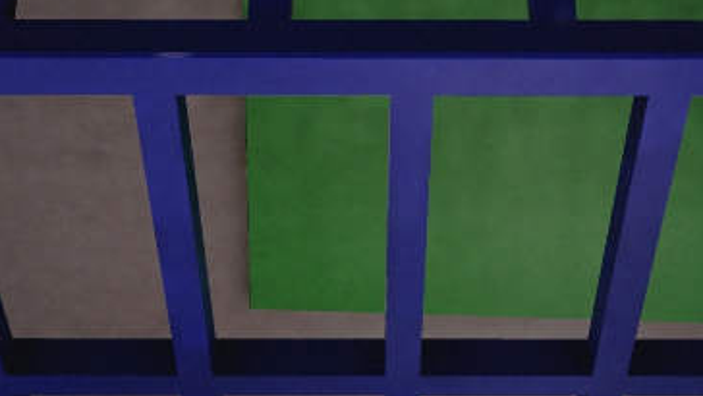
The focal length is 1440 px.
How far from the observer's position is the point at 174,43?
0.098m

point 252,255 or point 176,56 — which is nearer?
point 176,56

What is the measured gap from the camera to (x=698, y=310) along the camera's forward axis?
0.334 meters

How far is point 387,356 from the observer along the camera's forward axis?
122mm

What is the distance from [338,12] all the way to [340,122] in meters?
0.029

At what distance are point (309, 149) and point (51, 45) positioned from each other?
20.0 centimetres

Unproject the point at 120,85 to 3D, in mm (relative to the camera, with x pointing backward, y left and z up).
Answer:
(-100, 16, 8)

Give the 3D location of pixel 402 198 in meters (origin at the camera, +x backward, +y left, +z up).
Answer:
(-0.108, -0.004, 0.000)

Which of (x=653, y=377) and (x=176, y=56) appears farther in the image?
(x=653, y=377)

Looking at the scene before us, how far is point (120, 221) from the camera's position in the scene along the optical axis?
318 millimetres

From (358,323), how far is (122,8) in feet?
0.347

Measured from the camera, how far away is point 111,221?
318 millimetres

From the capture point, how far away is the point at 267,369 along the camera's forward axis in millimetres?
125

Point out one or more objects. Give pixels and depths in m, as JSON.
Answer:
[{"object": "cage", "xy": [437, 62], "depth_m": 0.098}]

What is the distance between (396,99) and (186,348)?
0.111ft

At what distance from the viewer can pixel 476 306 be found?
1.095 ft

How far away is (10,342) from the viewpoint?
0.127 m

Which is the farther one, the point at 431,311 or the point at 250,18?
the point at 431,311
